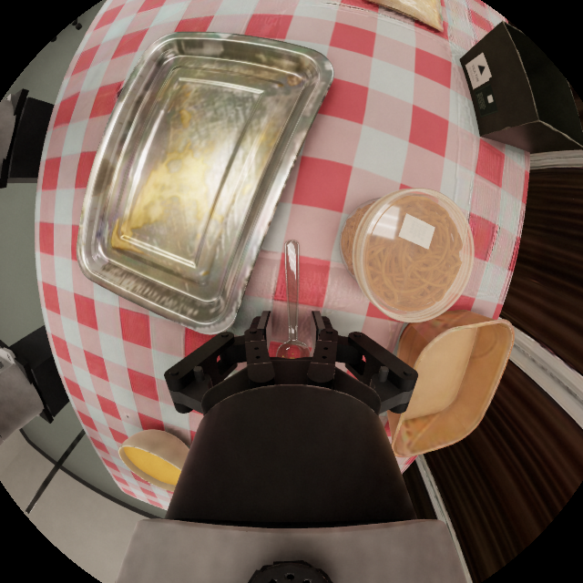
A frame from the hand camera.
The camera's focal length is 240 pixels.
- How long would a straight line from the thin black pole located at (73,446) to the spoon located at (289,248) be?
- 119.0 centimetres
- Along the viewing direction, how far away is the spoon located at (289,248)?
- 18.5 centimetres
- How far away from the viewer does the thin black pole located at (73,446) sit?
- 54.3 centimetres
